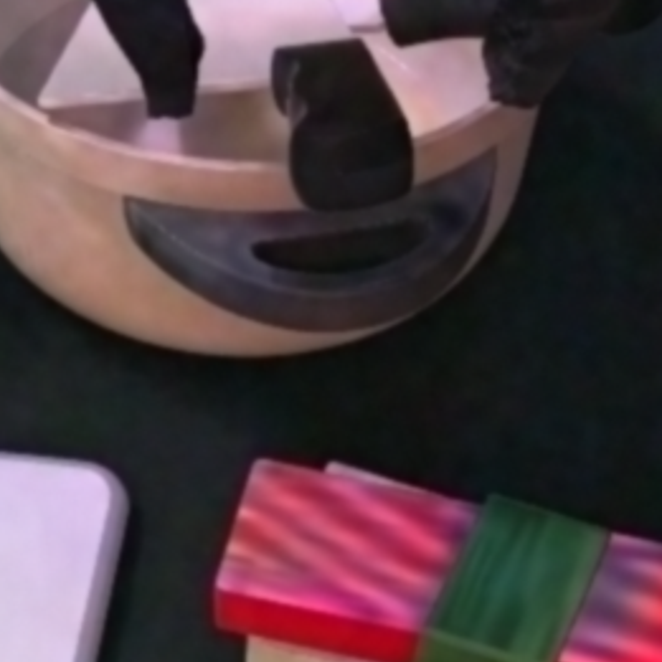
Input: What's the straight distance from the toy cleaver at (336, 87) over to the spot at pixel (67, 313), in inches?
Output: 4.0
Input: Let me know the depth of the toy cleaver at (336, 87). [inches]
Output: 10.2
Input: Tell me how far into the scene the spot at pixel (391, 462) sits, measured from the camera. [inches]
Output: 12.8
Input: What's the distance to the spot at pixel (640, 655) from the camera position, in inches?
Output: 10.1
